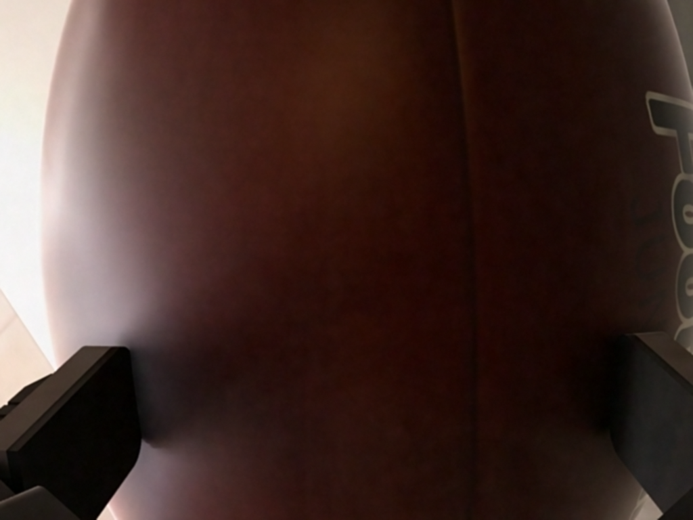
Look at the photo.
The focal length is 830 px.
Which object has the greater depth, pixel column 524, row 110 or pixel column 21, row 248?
pixel column 21, row 248
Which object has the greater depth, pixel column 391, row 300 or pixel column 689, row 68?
pixel column 689, row 68
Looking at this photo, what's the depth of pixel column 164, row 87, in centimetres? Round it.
13
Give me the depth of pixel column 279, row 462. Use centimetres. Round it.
13
